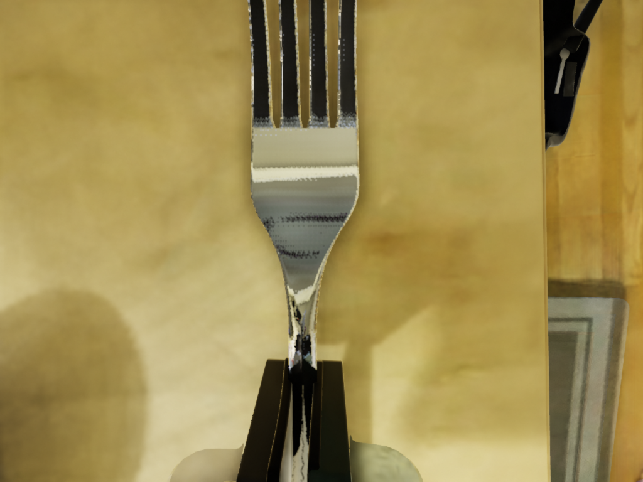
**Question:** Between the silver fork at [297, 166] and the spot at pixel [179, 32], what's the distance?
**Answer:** 2.3 inches or so.

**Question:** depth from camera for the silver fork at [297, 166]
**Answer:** Close to 3.7 inches.

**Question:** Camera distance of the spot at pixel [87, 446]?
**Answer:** About 4.9 inches from the camera.

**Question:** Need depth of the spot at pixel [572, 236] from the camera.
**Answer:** Looks like 41.4 inches.

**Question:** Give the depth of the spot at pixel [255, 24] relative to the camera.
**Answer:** 3.2 inches from the camera.

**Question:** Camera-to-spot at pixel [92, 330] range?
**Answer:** About 4.7 inches.

